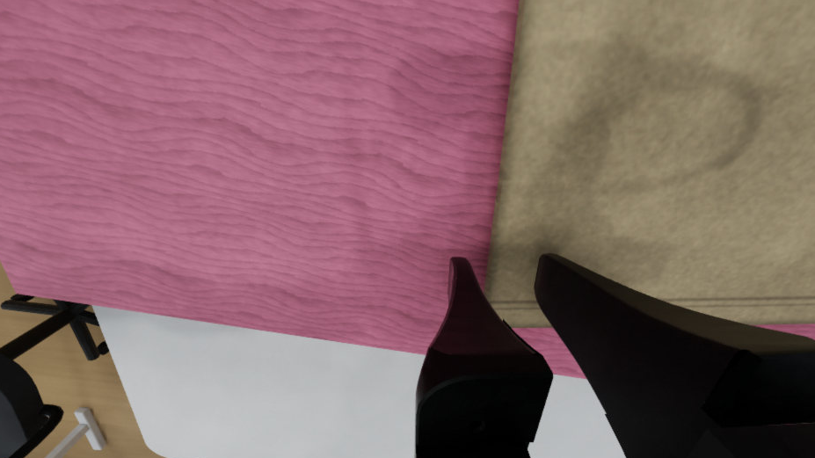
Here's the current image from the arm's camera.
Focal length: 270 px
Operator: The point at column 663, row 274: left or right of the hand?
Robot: Right.
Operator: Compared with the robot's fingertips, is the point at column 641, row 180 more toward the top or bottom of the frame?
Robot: Top.
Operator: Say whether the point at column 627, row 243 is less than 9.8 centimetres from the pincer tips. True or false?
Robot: True.
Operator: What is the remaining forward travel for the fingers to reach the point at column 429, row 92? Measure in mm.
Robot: About 15 millimetres.
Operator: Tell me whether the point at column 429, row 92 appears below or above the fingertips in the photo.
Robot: Above.
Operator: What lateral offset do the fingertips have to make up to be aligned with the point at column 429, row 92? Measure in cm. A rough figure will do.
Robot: 3 centimetres left.
